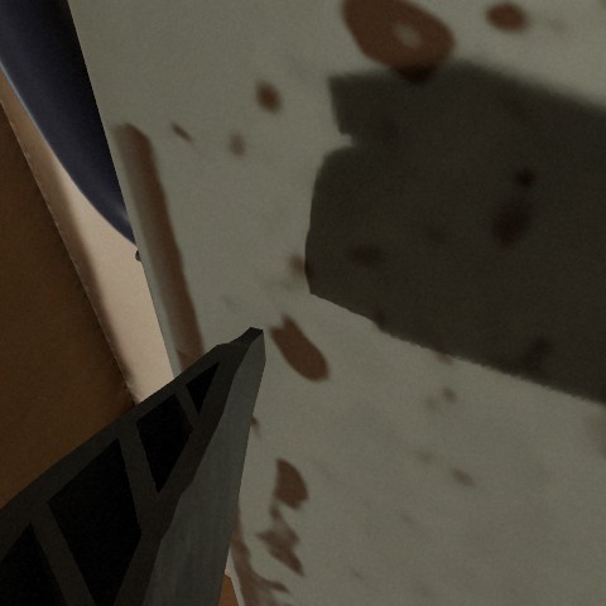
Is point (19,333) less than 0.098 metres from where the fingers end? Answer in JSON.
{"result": false}
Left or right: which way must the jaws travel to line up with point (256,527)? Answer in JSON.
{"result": "left"}
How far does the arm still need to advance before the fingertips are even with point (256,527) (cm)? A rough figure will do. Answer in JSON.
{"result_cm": 3}
